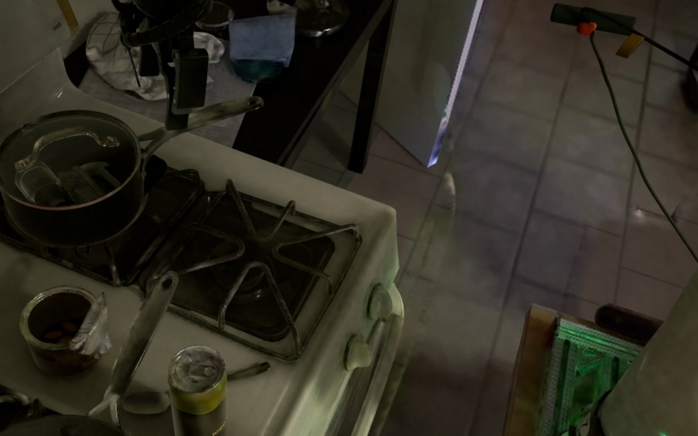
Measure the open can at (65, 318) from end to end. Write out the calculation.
True size ~ 10.3 cm
Opposite edges: (51, 287), (87, 369)
Size in the image = sqrt((87 - 51)**2 + (369 - 287)**2) = 90 px
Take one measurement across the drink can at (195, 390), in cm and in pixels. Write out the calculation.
True size ~ 5.5 cm
Opposite edges: (169, 391), (226, 390)
Size in the image = sqrt((226 - 169)**2 + (391 - 390)**2) = 57 px
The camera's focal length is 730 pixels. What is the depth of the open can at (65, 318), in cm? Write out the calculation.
Depth = focal length * true size / size in the image = 730 * 10.3 / 90 = 83.5 cm
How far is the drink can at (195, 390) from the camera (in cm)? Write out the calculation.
Depth = focal length * true size / size in the image = 730 * 5.5 / 57 = 70.4 cm
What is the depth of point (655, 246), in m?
2.347
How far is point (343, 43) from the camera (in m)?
1.626
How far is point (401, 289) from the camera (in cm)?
212.0
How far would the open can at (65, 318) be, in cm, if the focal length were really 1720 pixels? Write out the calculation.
Depth = focal length * true size / size in the image = 1720 * 10.3 / 90 = 196.8 cm
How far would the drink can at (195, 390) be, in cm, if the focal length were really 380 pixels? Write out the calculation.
Depth = focal length * true size / size in the image = 380 * 5.5 / 57 = 36.7 cm
